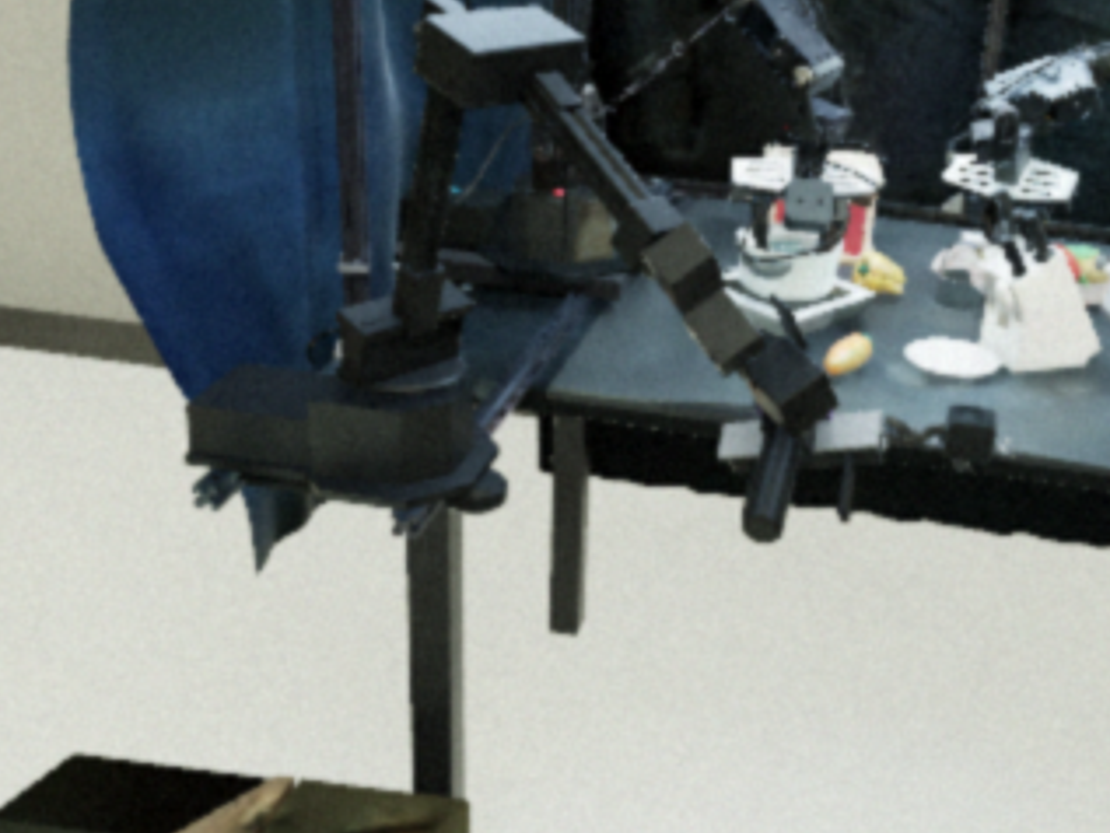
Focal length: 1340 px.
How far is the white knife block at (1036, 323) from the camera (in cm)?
141.9
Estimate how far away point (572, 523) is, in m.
2.14
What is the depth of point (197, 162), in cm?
111.7
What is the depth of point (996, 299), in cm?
137.7
